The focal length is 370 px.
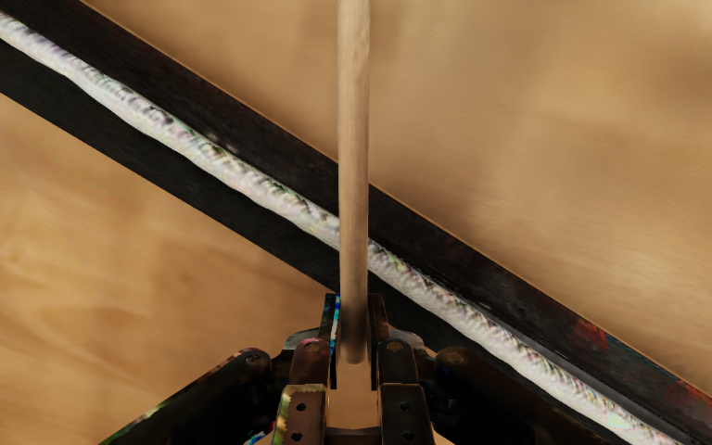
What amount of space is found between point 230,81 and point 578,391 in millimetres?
285

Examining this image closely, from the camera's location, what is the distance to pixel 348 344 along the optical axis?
16.3 centimetres

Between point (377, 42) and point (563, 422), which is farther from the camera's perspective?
point (377, 42)

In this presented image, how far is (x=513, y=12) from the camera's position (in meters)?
0.22

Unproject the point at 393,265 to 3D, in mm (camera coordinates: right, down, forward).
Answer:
(21, 24, 204)

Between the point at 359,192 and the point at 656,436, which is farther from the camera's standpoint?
the point at 656,436

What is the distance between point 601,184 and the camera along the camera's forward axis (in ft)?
0.81

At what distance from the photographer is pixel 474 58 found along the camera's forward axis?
0.23 meters

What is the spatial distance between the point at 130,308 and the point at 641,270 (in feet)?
1.27

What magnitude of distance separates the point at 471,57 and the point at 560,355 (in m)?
0.19

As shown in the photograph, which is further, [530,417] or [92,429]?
[92,429]

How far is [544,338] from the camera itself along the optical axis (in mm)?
218

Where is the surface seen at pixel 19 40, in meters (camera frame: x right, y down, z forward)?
(-0.175, -0.094, 0.194)

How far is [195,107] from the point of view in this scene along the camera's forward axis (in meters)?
0.20

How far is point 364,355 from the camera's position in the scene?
0.17 metres

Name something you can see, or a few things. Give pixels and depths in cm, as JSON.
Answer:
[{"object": "white strip", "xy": [235, 179], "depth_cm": 19.8}]

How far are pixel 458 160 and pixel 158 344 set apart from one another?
0.28 m

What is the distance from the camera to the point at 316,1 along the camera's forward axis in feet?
0.76
